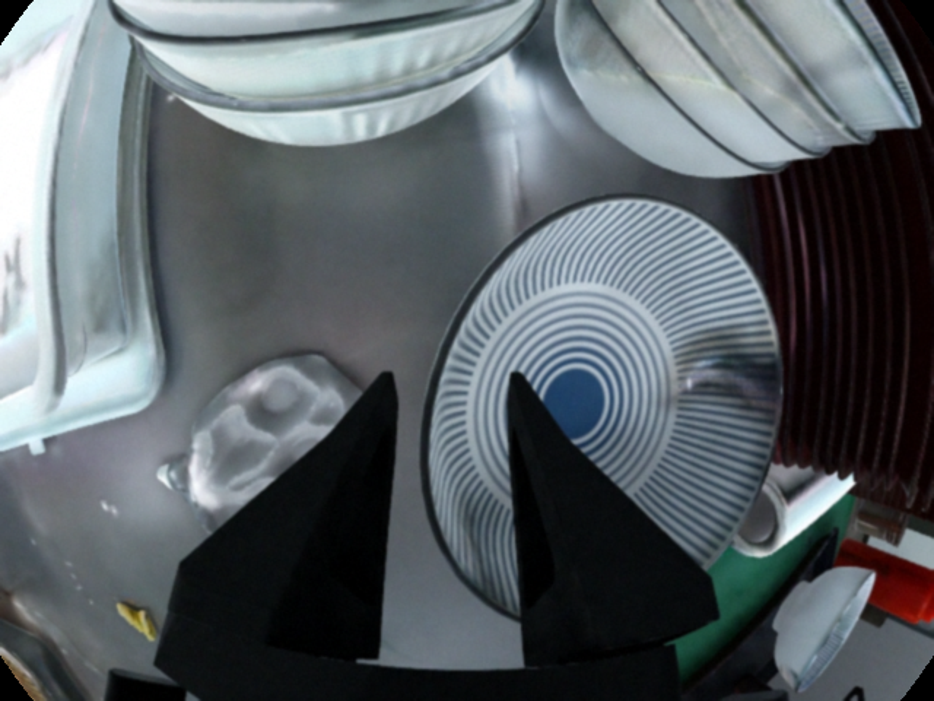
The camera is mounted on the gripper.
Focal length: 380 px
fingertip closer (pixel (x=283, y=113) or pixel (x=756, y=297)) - Pixel (x=283, y=113).
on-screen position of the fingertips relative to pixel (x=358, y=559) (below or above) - Above.
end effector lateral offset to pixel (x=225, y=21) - 1.8 in left.
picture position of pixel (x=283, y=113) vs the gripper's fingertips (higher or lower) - Higher.
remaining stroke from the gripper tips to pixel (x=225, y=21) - 0.3 in.
